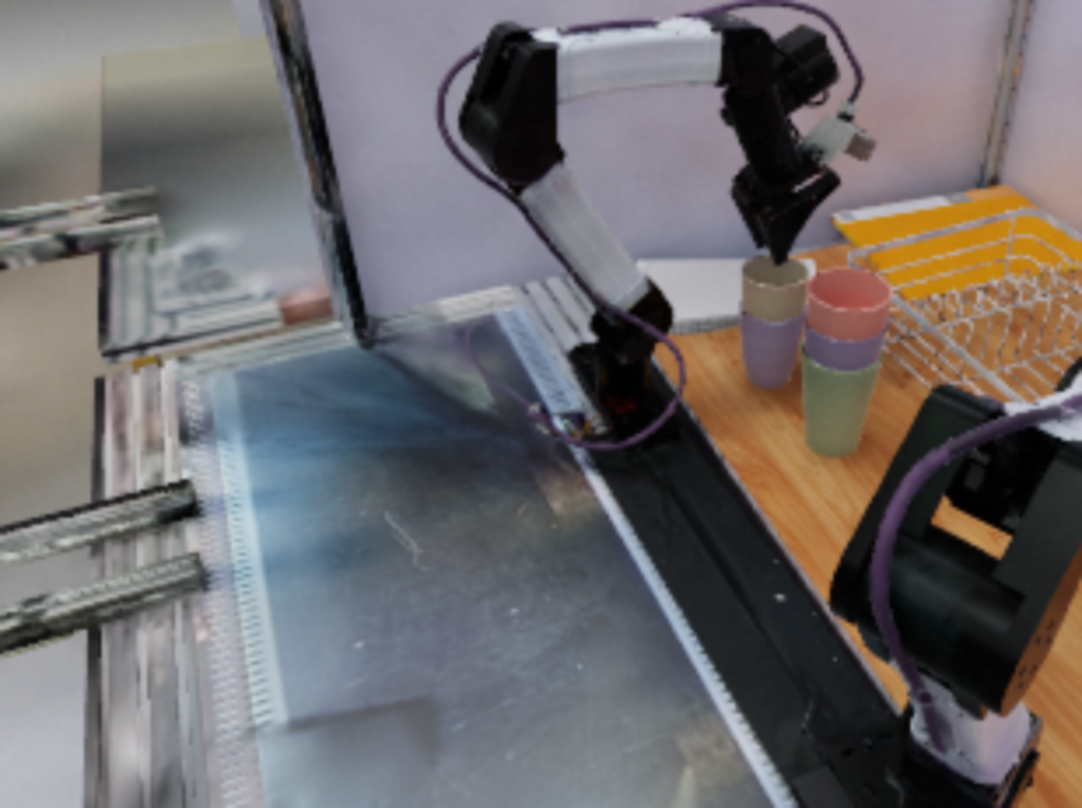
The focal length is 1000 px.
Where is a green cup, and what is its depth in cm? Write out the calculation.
Location: (845, 414)
Opposite edges: (802, 396), (867, 408)
Size in the image = sqrt((867 - 802)^2 + (408 - 396)^2) = 66 px
Physical size: about 7.1 cm
Distance = focal length * physical size / size in the image = 1000 * 7.1 / 66 = 107.6 cm
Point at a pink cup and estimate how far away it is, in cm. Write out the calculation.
Location: (831, 313)
Opposite edges: (806, 306), (889, 306)
Size in the image = 889 - 806 = 83 px
Physical size: about 8.2 cm
Distance = focal length * physical size / size in the image = 1000 * 8.2 / 83 = 98.8 cm
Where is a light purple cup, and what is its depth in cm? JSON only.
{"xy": [758, 358], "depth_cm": 117.8}
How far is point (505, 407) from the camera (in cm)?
117.4
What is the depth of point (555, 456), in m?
1.103
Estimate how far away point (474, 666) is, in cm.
87.6
